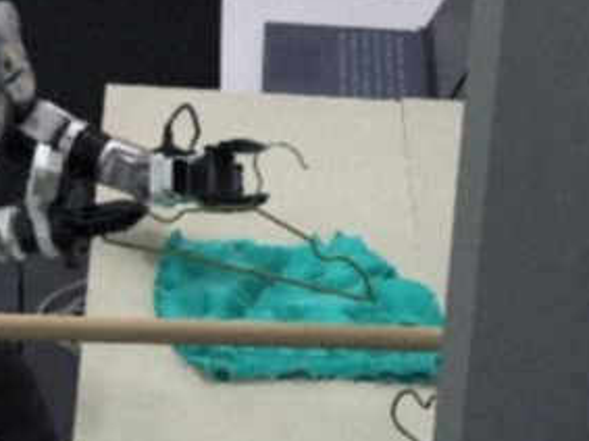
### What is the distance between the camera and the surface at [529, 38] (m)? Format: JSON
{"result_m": 2.10}

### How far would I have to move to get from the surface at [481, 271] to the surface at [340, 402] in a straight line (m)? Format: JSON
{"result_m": 1.28}

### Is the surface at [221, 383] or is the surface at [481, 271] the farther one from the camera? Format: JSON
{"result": "surface at [221, 383]"}

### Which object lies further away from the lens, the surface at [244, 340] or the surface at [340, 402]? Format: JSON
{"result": "surface at [340, 402]"}

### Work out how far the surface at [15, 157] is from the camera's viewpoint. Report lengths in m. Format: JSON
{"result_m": 3.72}

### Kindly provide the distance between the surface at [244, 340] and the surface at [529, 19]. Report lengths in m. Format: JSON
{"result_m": 0.86}

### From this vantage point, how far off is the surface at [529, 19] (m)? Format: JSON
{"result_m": 2.09}

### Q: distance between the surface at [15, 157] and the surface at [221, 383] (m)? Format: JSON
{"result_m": 0.46}

